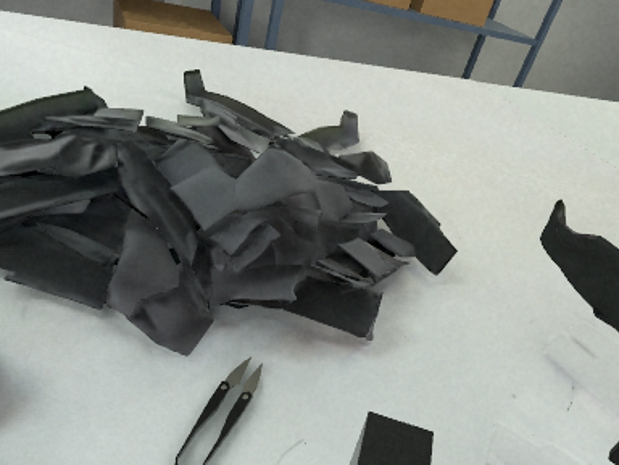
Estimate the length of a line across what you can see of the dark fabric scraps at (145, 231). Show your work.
True span ≈ 19.0 cm
Edges: (130, 140), (166, 348)
Span in the image = √((166 − 130)² + (348 − 140)²) = 211 px
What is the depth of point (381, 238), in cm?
54.9
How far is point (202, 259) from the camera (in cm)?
40.6
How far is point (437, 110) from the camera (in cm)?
114.0
